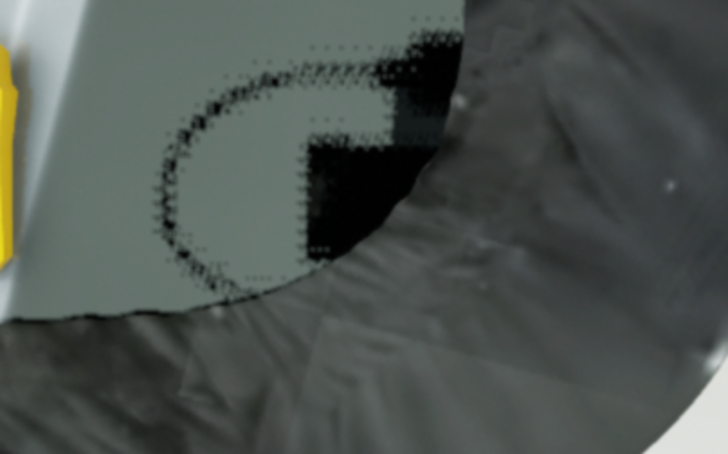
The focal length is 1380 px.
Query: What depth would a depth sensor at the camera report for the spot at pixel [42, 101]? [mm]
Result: 378
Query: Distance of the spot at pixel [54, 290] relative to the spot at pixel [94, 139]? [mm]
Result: 43
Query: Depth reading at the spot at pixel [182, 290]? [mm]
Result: 382
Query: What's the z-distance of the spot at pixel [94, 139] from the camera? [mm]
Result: 379
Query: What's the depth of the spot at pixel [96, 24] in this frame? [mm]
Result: 376
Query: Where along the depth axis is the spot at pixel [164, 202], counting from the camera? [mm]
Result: 379
